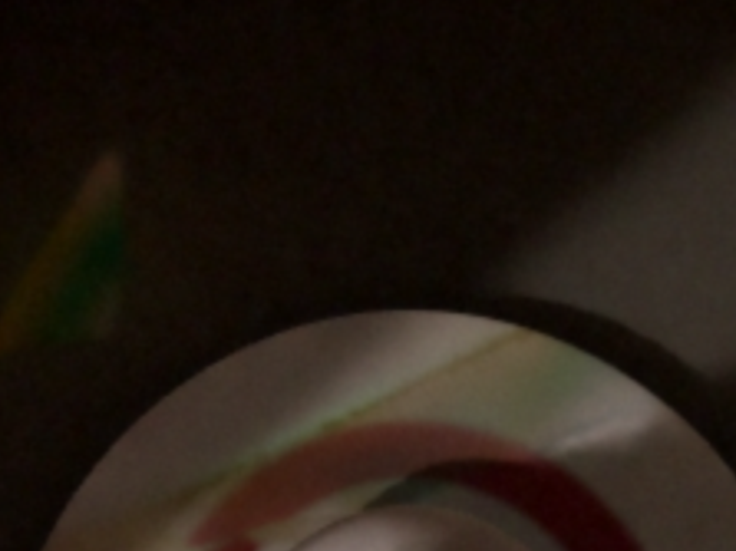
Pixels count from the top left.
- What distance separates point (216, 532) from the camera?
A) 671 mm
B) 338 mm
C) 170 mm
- C)
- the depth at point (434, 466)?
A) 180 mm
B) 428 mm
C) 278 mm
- A)
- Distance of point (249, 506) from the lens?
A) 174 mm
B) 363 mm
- A)
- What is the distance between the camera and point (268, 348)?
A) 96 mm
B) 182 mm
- B)
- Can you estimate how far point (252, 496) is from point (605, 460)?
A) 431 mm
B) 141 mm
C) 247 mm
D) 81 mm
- D)
